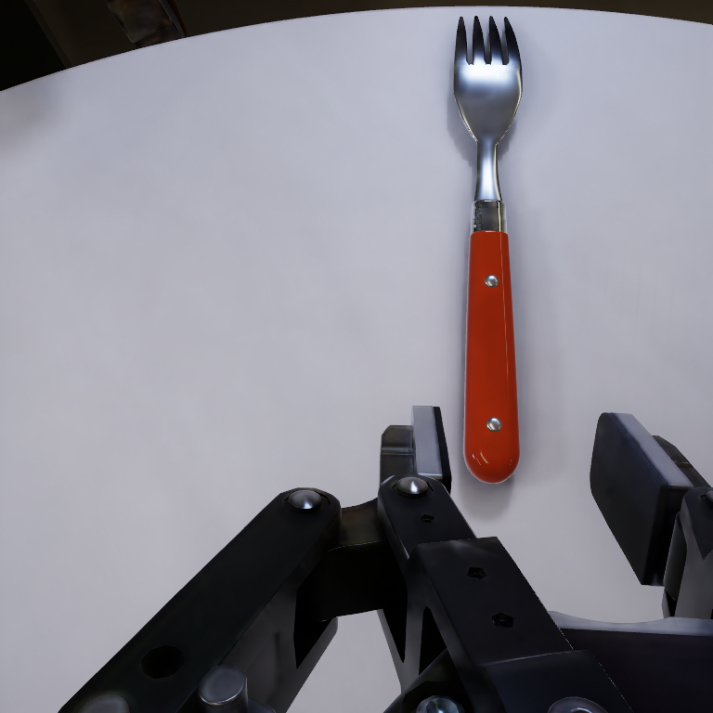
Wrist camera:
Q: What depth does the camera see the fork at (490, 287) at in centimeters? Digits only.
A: 23.4
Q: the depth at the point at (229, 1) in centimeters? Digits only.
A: 125.9
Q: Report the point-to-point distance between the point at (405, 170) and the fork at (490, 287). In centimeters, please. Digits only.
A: 6.3
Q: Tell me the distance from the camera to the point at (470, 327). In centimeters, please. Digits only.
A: 23.1
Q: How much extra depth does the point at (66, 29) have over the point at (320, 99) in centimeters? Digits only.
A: 97.2
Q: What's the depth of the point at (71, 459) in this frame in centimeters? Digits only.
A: 23.1
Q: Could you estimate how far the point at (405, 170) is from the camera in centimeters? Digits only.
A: 26.4
